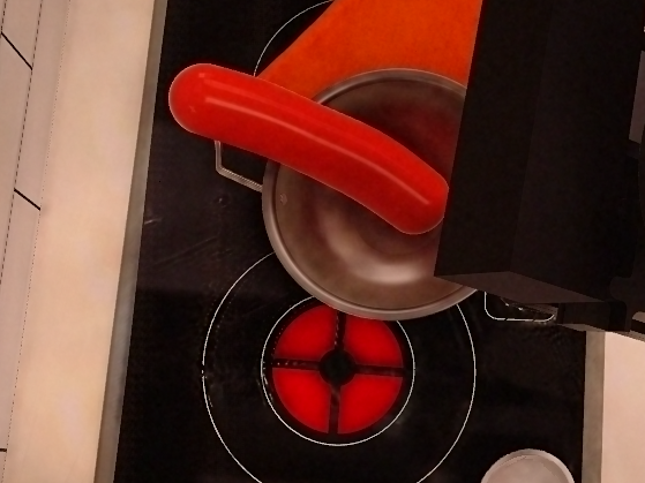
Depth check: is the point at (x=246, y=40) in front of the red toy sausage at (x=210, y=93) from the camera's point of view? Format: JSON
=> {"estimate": false}
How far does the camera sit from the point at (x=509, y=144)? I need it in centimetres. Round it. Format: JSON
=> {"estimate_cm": 21}
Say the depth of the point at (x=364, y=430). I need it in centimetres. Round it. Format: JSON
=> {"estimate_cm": 41}
